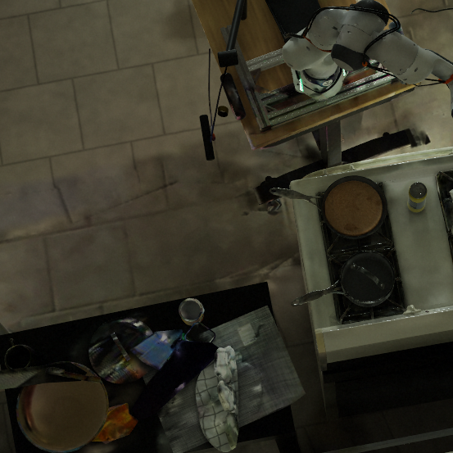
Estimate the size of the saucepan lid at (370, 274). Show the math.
Physical size ≈ 16.4 cm
Endpoints: (349, 296), (386, 258)
Size in pixels = √((386 - 349)² + (296 - 258)²) = 53 px
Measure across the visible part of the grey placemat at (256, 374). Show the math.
Physical size ≈ 33.1 cm
Endpoints: (233, 319), (273, 412)
Size in pixels = √((273 - 233)² + (412 - 319)²) = 101 px
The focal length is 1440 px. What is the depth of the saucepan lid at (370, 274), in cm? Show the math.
Distance = focal length · physical size / size in pixels = 1440 · 16.4 / 53 = 445.6 cm
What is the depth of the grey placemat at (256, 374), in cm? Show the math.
Distance = focal length · physical size / size in pixels = 1440 · 33.1 / 101 = 471.9 cm
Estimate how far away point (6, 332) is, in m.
5.19
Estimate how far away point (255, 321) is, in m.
4.65
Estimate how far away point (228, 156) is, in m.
5.58
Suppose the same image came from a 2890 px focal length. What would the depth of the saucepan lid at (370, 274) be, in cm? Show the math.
Distance = focal length · physical size / size in pixels = 2890 · 16.4 / 53 = 894.3 cm
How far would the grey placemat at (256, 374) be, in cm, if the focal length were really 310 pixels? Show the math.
Distance = focal length · physical size / size in pixels = 310 · 33.1 / 101 = 101.6 cm
